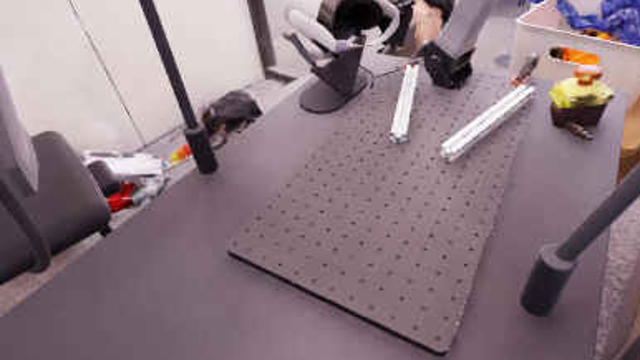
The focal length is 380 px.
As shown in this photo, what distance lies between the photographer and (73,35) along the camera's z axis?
5.692 feet

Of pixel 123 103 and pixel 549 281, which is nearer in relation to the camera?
pixel 549 281

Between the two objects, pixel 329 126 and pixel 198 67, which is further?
pixel 198 67

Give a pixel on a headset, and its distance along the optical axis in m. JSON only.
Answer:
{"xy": [309, 5], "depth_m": 0.649}

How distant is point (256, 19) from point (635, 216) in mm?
2227

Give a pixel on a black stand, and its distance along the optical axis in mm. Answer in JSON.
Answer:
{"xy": [332, 97], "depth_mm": 798}

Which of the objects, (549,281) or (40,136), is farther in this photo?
(40,136)

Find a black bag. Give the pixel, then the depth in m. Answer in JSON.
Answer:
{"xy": [226, 120], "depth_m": 2.082}

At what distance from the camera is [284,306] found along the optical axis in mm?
458

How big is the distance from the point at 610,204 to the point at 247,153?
0.533 meters

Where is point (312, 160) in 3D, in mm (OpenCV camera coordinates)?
(-11, -33, 638)

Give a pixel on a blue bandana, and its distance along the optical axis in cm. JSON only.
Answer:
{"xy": [625, 14], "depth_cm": 94.4}

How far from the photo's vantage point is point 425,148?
0.629 m

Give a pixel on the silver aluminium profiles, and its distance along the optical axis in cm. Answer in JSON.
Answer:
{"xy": [465, 143], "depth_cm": 59.0}

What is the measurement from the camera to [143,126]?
2140 millimetres

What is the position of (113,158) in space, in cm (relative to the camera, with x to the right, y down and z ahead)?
(-99.2, -10.5, 187.7)

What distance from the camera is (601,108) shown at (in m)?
0.620

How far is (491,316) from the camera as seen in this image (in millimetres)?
419

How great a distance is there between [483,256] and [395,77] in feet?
1.551

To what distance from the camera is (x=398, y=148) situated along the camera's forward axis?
0.637 meters

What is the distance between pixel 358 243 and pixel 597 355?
3.435 ft

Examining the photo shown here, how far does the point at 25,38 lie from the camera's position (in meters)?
1.609
